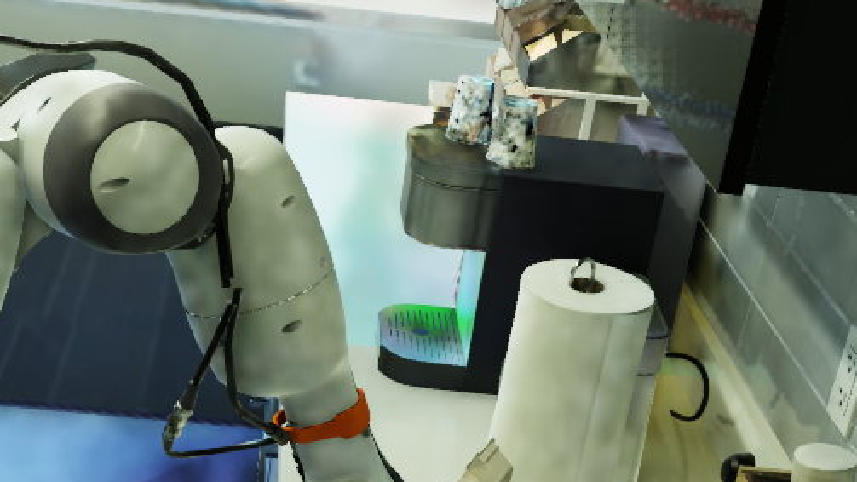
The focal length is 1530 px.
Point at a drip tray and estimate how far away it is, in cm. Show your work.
Pixel: (402, 351)
Endpoints: (375, 341), (463, 350)
Apparent size = sqrt((463 - 375)**2 + (350 - 341)**2) = 88 px
True size ~ 12.7 cm
Depth = focal length * true size / apparent size = 1530 * 12.7 / 88 = 220.8 cm
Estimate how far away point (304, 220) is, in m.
1.035
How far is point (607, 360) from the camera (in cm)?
165.5
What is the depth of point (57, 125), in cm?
92.4
